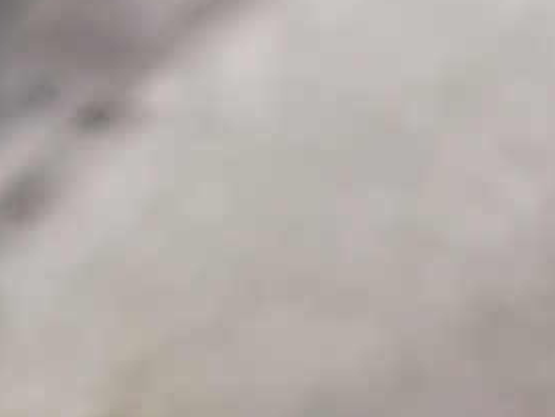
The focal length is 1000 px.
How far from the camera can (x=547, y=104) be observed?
0.398ft

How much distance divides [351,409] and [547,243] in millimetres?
35

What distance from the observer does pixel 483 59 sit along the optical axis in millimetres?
122

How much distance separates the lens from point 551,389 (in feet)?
0.428

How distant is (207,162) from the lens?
0.417ft

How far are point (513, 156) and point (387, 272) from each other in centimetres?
2.2

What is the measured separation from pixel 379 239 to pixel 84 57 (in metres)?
0.044

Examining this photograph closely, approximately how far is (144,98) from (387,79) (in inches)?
1.20

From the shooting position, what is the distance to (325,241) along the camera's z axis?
5.12 inches

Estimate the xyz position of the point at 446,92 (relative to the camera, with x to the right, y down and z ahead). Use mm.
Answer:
(21, -15, 124)

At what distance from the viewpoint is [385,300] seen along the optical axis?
13.2 cm

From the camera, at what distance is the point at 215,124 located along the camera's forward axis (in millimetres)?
125

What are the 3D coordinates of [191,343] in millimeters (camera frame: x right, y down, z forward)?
(-11, 18, 134)

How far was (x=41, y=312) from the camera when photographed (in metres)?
0.133

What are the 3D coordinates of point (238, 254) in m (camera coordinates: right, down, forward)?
(-0.005, 0.006, 0.131)

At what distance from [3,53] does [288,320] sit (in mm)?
50

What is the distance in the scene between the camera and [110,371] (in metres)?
0.136
